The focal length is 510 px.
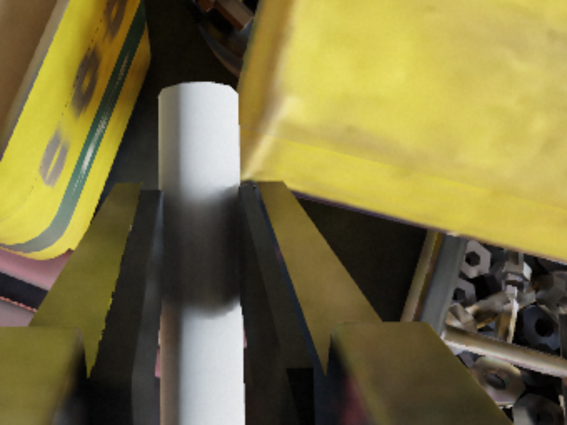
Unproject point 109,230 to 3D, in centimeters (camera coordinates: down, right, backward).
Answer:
(0.2, -2.1, -5.7)

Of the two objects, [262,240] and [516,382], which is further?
[516,382]

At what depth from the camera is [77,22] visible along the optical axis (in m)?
0.141

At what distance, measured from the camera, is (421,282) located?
23.1 cm

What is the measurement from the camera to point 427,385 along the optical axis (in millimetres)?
31

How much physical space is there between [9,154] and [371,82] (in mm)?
90

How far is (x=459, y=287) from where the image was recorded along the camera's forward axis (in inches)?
9.25

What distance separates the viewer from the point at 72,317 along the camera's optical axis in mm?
41

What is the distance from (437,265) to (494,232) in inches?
1.98

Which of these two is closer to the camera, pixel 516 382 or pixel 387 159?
pixel 387 159

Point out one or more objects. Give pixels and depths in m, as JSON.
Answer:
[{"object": "white chalk stick", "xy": [210, 329], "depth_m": 0.069}, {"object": "yellow square tin", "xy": [84, 125], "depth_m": 0.174}]

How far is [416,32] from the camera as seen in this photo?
0.115 meters

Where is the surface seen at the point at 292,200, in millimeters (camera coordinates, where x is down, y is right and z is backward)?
(-2, 1, -70)

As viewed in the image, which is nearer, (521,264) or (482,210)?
(482,210)

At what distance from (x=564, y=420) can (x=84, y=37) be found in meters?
0.236

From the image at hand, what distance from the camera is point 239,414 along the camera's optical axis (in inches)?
2.84

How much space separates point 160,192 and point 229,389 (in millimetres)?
29

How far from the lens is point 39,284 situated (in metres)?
0.202
